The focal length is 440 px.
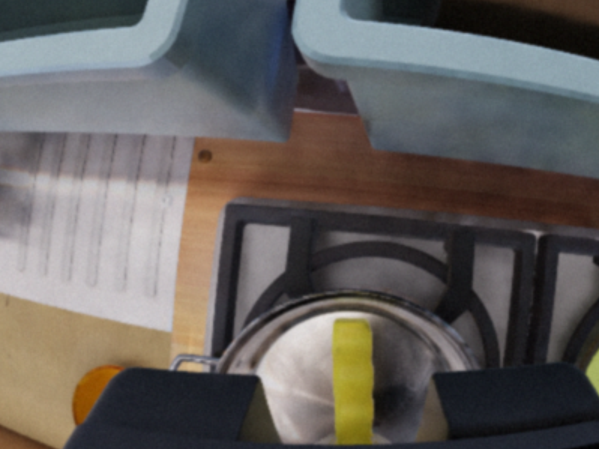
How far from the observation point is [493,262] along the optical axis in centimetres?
17.9

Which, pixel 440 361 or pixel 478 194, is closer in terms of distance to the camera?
pixel 440 361

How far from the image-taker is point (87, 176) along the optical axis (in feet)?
0.729

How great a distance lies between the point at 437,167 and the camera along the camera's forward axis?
19.8 cm

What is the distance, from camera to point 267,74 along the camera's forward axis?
102 millimetres

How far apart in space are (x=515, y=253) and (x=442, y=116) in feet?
0.430

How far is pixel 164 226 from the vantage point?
0.213 metres

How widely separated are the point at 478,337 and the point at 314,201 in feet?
0.313

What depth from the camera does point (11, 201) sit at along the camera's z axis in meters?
0.229

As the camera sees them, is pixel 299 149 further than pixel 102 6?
Yes

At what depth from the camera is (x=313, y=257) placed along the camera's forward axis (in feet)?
0.577

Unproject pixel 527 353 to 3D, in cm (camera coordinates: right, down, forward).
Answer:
(10.0, 5.8, 17.0)

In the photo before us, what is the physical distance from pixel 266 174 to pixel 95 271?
0.343 ft

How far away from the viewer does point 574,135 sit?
66mm

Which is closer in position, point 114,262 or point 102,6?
point 102,6

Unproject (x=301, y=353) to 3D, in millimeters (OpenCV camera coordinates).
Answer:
(0, 50, 165)

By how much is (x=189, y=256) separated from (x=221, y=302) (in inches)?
1.48
